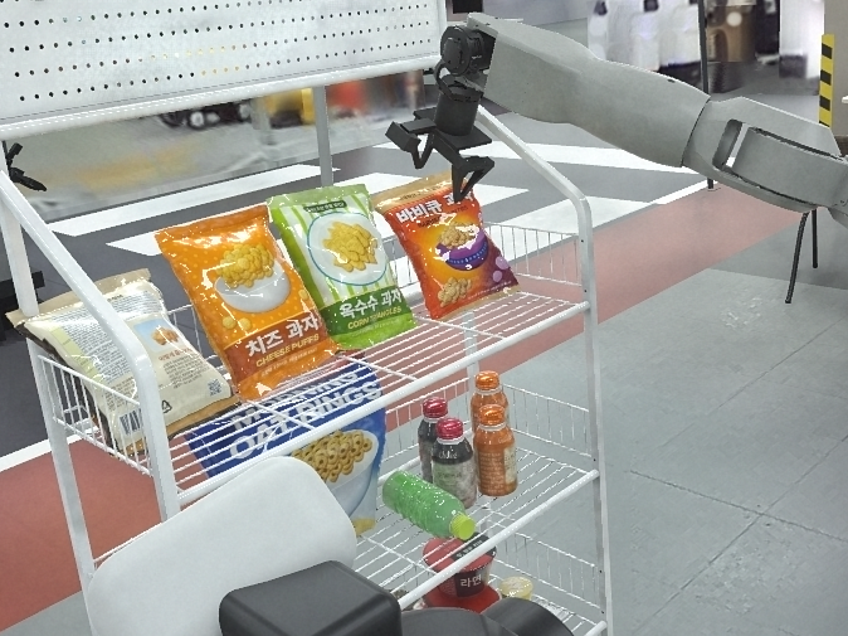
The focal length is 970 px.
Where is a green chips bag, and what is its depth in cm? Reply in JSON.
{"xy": [339, 223], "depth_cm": 133.4}
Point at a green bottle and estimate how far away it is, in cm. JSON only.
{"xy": [438, 515], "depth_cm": 130.0}
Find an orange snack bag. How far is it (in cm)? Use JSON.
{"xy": [272, 306], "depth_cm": 121.0}
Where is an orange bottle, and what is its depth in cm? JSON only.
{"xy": [493, 454], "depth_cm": 139.6}
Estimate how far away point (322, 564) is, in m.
0.571
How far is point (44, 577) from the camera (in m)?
2.477
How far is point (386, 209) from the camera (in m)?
1.413
